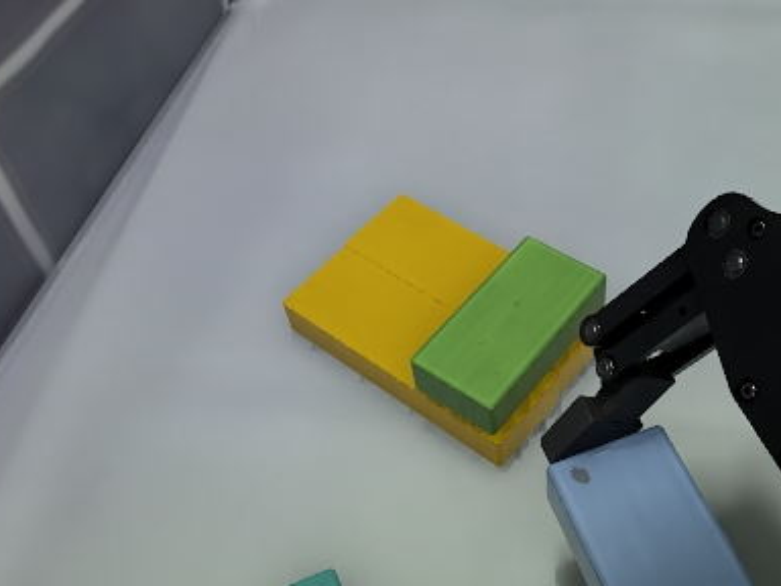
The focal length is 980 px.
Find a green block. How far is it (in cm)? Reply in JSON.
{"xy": [462, 377], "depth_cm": 28.0}
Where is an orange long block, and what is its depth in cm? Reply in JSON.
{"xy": [352, 322], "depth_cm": 31.3}
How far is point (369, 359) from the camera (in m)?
0.303
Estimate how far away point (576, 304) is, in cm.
29.4
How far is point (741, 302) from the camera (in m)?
0.194
